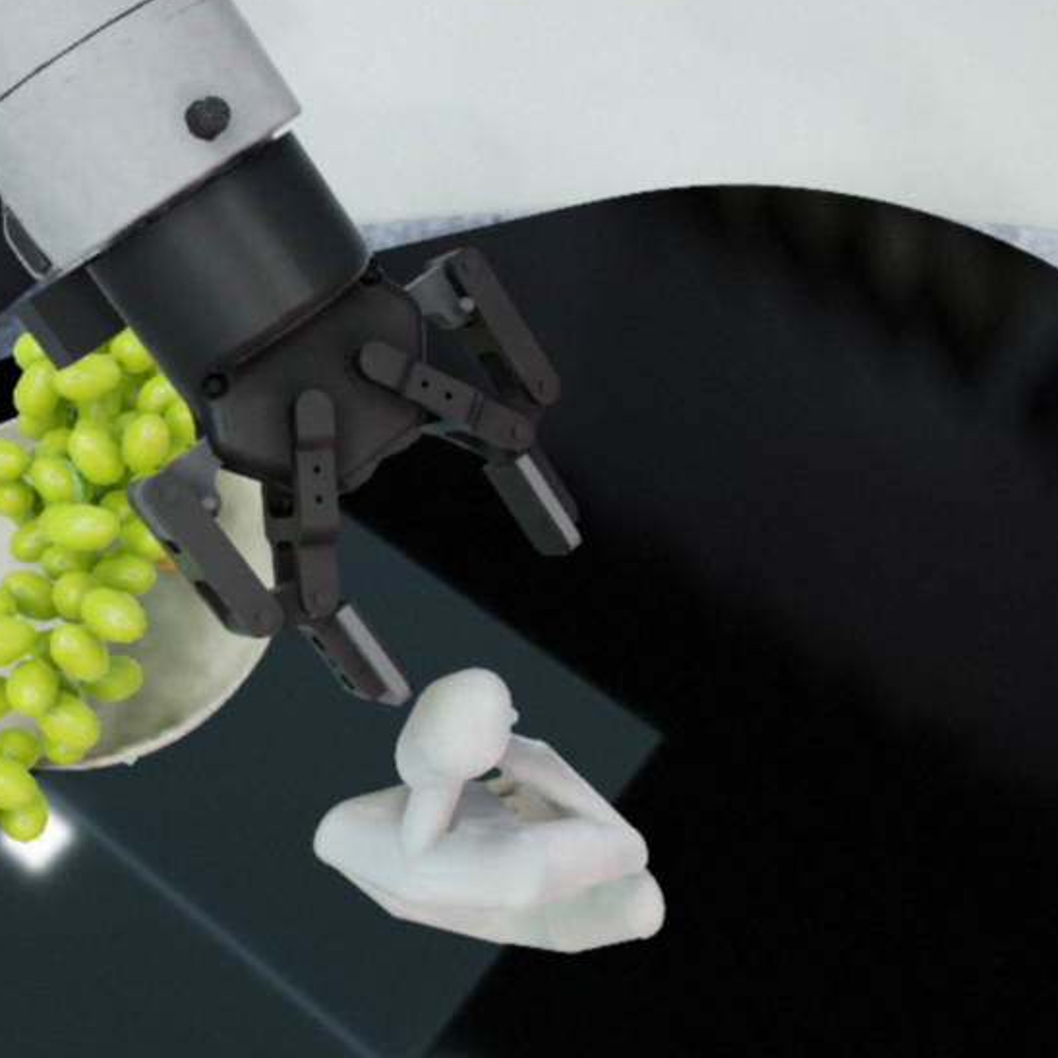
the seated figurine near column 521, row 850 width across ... 3.0 inches
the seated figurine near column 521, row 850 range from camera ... 20.8 inches
